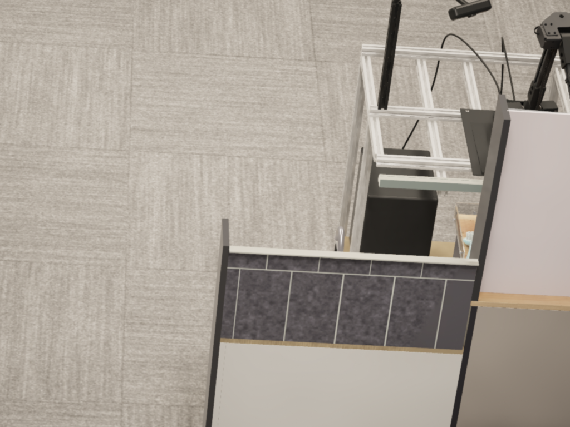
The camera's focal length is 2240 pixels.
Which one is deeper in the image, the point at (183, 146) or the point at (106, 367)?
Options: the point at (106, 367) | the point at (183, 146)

the point at (183, 146)

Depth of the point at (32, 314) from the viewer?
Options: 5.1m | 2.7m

5.1m

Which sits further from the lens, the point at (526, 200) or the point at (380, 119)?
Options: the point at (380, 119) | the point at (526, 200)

the point at (380, 119)

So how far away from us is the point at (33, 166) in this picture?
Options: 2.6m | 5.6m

5.6m

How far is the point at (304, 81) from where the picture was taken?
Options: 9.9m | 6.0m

6.0m

